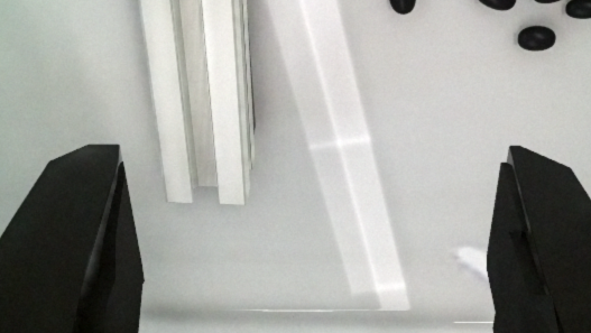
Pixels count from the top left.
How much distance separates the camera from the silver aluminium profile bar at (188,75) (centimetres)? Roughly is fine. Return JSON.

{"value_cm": 22}

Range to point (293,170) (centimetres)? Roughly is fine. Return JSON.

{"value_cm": 26}

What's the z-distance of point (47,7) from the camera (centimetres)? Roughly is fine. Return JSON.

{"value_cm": 23}

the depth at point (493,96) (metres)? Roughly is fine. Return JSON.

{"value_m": 0.24}

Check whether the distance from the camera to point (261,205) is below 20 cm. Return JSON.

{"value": false}

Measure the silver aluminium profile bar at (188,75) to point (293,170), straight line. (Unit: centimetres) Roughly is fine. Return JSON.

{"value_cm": 5}

